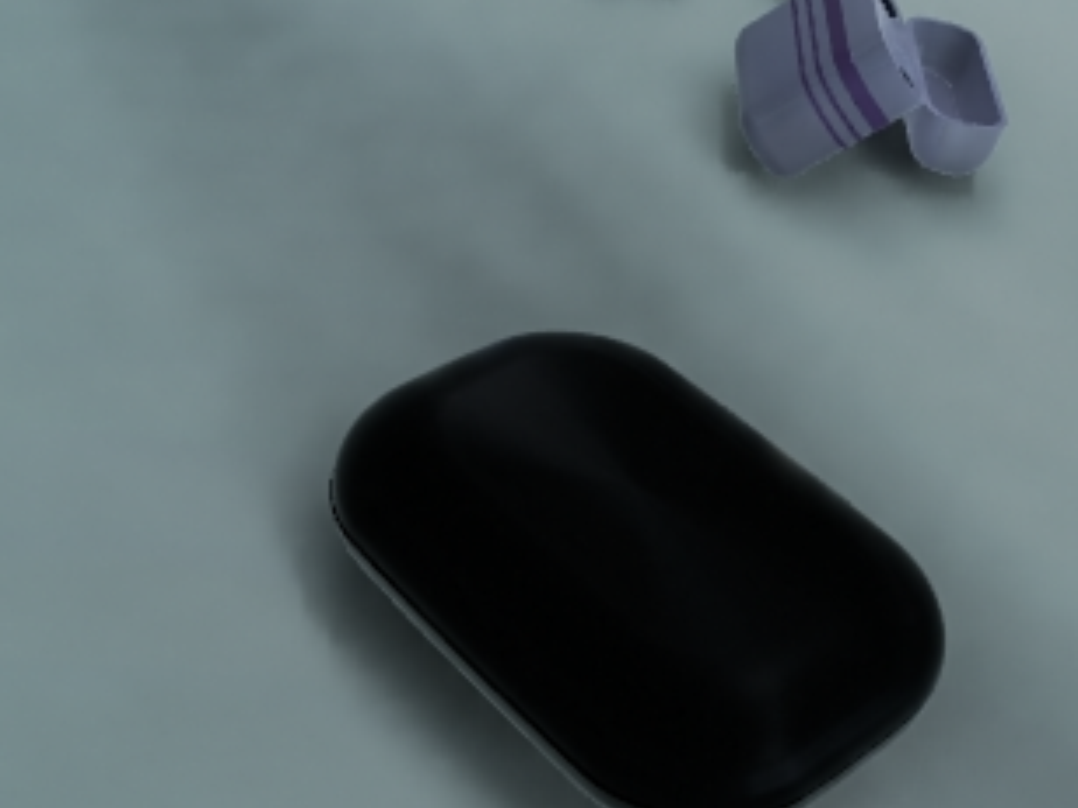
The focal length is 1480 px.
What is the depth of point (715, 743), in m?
0.18
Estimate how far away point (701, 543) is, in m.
0.20
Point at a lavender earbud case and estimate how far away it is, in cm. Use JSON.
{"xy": [862, 75], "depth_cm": 29.6}
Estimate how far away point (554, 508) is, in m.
0.20
